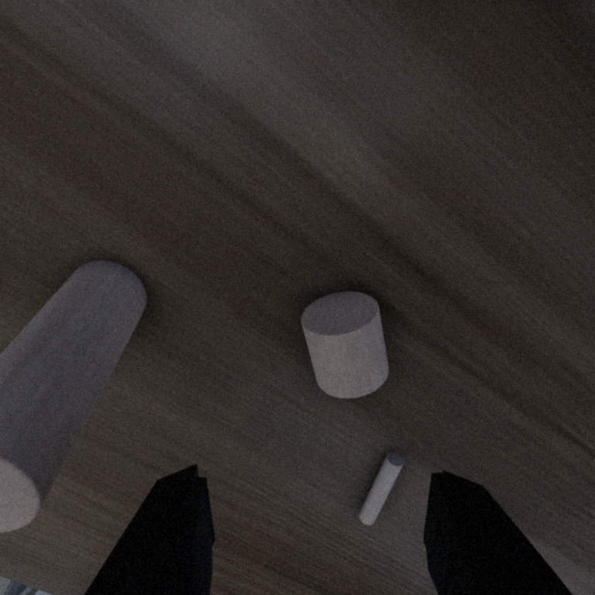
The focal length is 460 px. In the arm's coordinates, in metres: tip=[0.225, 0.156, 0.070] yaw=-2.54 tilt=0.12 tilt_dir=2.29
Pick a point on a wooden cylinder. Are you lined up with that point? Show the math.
Wooden cylinder: pixel (352, 363)
Going straight down, the gripper lands at: (311, 345)
Gap right in the picture ~ 0.014 m
Gap up in the picture ~ -0.002 m
Picture right, in the arm's axes = (cos(yaw), sin(yaw)) = (cos(-2.54), sin(-2.54)) = (-0.824, -0.566)
Picture up, in the arm's axes = (-sin(yaw), cos(yaw)) = (0.566, -0.824)
Move = gap right * picture right + gap up * picture up = 0.014 * (-0.824, -0.566) + (-0.002) * (0.566, -0.824) = (-0.013, -0.006) m
Goal = tip + move = (0.225, 0.156) + (-0.013, -0.006) = (0.212, 0.150) m
Length of the move = sqrt((-0.013)**2 + (-0.006)**2) = 0.014 m
Lined up (within 0.02 m)? 0.014 < 0.02, so yes
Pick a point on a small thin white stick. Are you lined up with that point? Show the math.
Small thin white stick: pixel (388, 473)
Going straight down, the gripper lands at: (311, 345)
Gap right in the picture ~ 0.039 m
Gap up in the picture ~ -0.088 m
Picture right, in the arm's axes = (cos(yaw), sin(yaw)) = (cos(-2.54), sin(-2.54)) = (-0.824, -0.566)
Picture up, in the arm's axes = (-sin(yaw), cos(yaw)) = (0.566, -0.824)
Move = gap right * picture right + gap up * picture up = 0.039 * (-0.824, -0.566) + (-0.088) * (0.566, -0.824) = (-0.082, 0.050) m
Goal = tip + move = (0.225, 0.156) + (-0.082, 0.050) = (0.143, 0.206) m
Length of the move = sqrt((-0.082)**2 + 0.050**2) = 0.096 m
Lined up (within 0.02 m)? 0.096 >= 0.02, so no
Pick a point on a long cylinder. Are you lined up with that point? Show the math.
Long cylinder: pixel (77, 353)
Going straight down, the gripper lands at: (311, 345)
Gap right in the picture ~ -0.069 m
Gap up in the picture ~ 0.020 m
Picture right, in the arm's axes = (cos(yaw), sin(yaw)) = (cos(-2.54), sin(-2.54)) = (-0.824, -0.566)
Picture up, in the arm's axes = (-sin(yaw), cos(yaw)) = (0.566, -0.824)
Move = gap right * picture right + gap up * picture up = -0.069 * (-0.824, -0.566) + 0.020 * (0.566, -0.824) = (0.068, 0.023) m
Goal = tip + move = (0.225, 0.156) + (0.068, 0.023) = (0.293, 0.179) m
Length of the move = sqrt(0.068**2 + 0.023**2) = 0.072 m
Lined up (within 0.02 m)? 0.072 >= 0.02, so no
